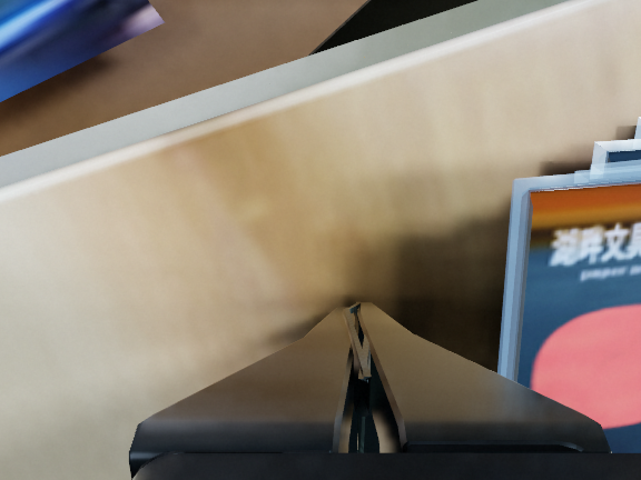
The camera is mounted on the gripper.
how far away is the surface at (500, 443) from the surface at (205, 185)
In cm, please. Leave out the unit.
8.0
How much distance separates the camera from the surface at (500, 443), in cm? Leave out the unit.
6.9
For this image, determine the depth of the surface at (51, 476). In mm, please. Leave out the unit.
153
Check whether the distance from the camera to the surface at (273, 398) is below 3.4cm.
no
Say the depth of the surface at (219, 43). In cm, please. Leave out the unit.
35.1
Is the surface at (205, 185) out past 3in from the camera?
yes
